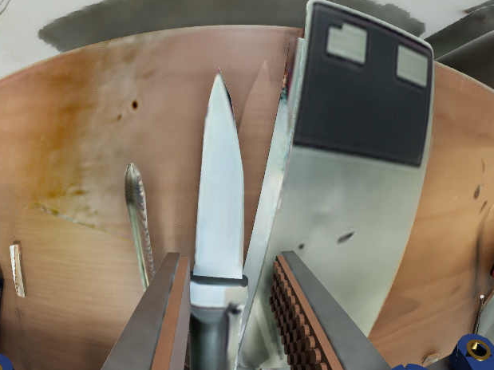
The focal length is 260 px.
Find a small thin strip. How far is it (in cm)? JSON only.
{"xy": [17, 264], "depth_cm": 9.3}
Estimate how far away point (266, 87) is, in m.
0.081
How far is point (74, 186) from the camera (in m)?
0.088
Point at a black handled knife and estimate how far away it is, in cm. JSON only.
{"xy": [227, 293], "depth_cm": 7.9}
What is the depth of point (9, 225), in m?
0.091
